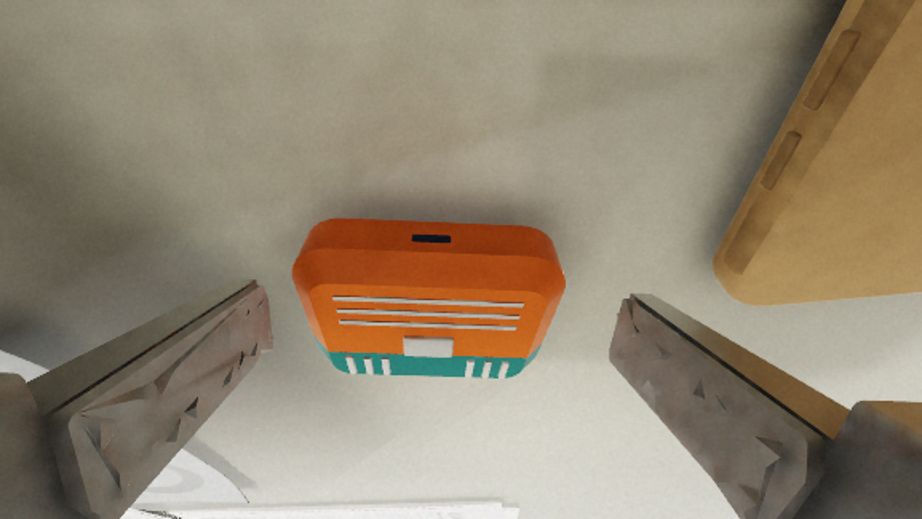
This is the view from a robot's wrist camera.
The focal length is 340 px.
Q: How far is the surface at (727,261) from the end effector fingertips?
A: 7.0 cm
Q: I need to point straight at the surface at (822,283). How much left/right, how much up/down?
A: Right 8.9 cm / up 0.5 cm
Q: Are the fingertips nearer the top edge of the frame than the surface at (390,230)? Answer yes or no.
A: No
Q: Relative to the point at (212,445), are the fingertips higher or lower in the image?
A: Higher
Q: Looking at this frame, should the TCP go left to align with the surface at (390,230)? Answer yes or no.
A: Yes
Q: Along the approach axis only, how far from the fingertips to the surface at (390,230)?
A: 0.8 cm
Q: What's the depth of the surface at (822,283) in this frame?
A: 8.1 cm
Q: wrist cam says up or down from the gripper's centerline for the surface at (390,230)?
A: Up
